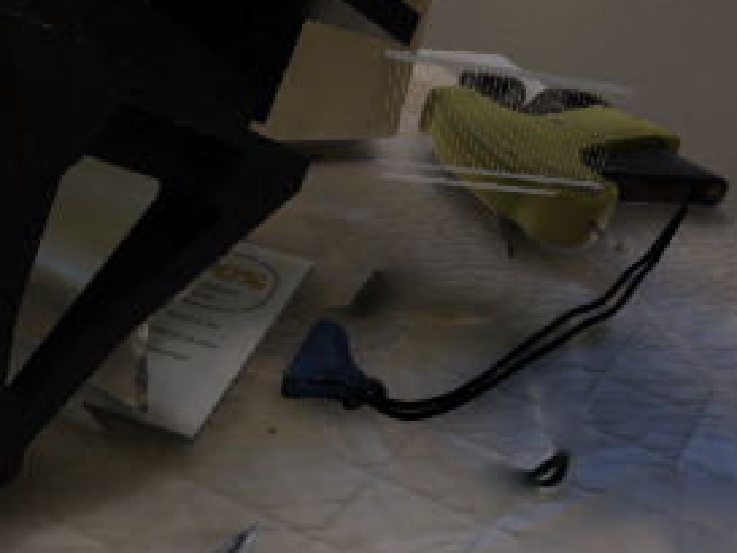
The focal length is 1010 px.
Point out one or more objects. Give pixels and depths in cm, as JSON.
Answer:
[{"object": "yellow-green tagging gun", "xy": [568, 182], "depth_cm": 38.7}, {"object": "dark blue plastic cap", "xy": [328, 341], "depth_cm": 29.7}]

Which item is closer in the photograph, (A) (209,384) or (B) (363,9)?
(B) (363,9)

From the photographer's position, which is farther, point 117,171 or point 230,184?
point 117,171

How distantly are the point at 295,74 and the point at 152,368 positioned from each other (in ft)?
0.60

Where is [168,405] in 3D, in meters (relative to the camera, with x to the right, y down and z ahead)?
(-0.051, 0.033, 0.256)

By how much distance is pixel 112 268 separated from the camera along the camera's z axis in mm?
178

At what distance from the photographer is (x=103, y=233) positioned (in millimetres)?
278

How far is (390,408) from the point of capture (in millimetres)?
282

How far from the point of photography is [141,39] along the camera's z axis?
0.463 ft

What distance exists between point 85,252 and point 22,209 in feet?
0.40

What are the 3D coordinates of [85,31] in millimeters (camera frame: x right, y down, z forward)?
(-38, -33, 133)

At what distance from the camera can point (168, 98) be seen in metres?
0.15

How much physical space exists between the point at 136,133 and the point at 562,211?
25.0 cm

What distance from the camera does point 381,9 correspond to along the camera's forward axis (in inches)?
6.55

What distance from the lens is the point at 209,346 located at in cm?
28.2

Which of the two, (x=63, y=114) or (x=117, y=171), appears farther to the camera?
(x=117, y=171)

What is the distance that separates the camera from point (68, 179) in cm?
29.7

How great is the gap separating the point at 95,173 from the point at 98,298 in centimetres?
14.0
